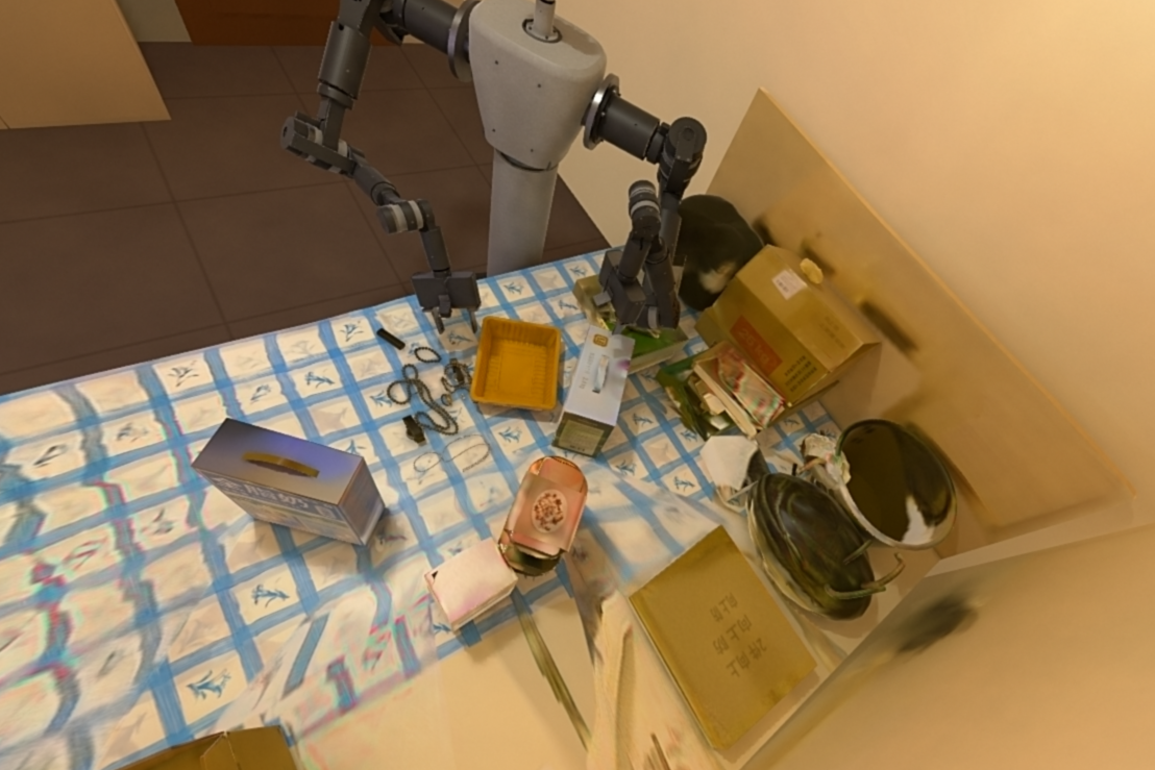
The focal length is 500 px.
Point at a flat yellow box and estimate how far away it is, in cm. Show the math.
Pixel: (698, 642)
Endpoints: (669, 674), (775, 602)
Size in the image = √((775 − 669)² + (674 − 602)²) = 128 px
Actual size ≈ 31.2 cm
Depth = focal length × actual size ÷ size in the image = 500 × 31.2 ÷ 128 = 121.9 cm
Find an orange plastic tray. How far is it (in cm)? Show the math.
Pixel: (504, 368)
Endpoints: (476, 357), (558, 371)
Size in the image = √((558 − 476)² + (371 − 357)²) = 83 px
Actual size ≈ 21.7 cm
Depth = focal length × actual size ÷ size in the image = 500 × 21.7 ÷ 83 = 130.7 cm
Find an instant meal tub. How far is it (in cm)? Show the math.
Pixel: (532, 525)
Endpoints: (530, 554), (565, 458)
Size in the image = √((565 − 530)² + (554 − 458)²) = 102 px
Actual size ≈ 20.9 cm
Depth = focal length × actual size ÷ size in the image = 500 × 20.9 ÷ 102 = 102.5 cm
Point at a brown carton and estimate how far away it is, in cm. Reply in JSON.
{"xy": [822, 343], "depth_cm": 133.5}
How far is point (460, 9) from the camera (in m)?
1.120
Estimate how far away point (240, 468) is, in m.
0.823
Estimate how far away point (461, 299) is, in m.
1.198
